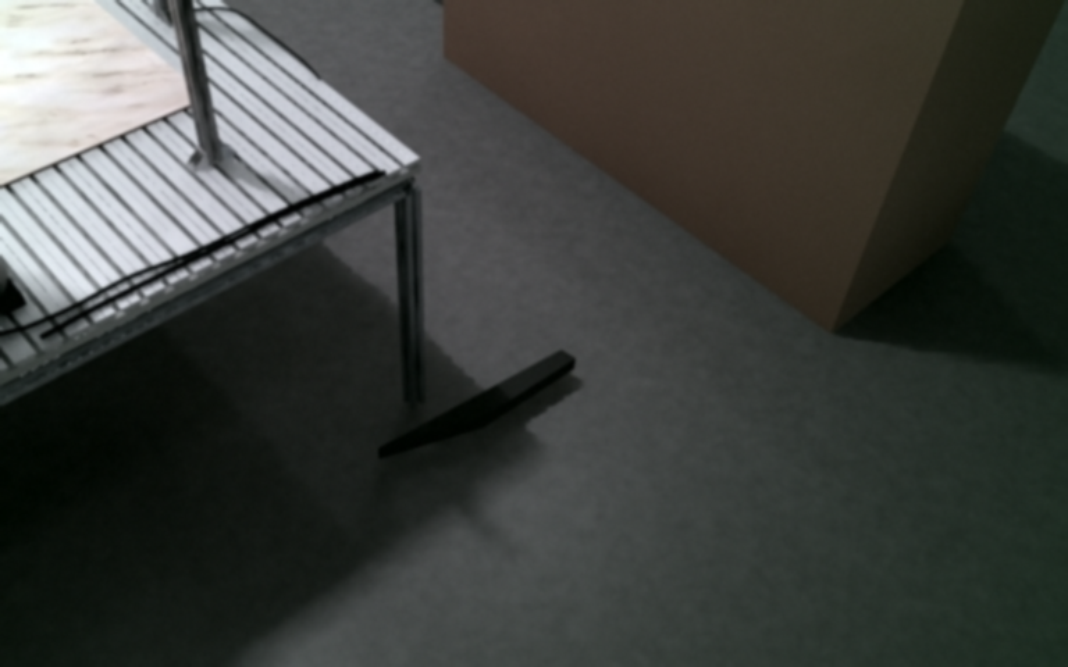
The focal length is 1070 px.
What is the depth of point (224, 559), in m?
2.258
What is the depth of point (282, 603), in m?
2.199
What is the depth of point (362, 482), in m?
2.407
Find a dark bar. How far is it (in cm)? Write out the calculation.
Position in the image: (440, 430)
Edges: (405, 451), (575, 359)
Size in the image = sqrt((575 - 405)**2 + (451 - 359)**2) = 193 px
True size ~ 46.7 cm
Distance = focal length * true size / size in the image = 1070 * 46.7 / 193 = 258.9 cm
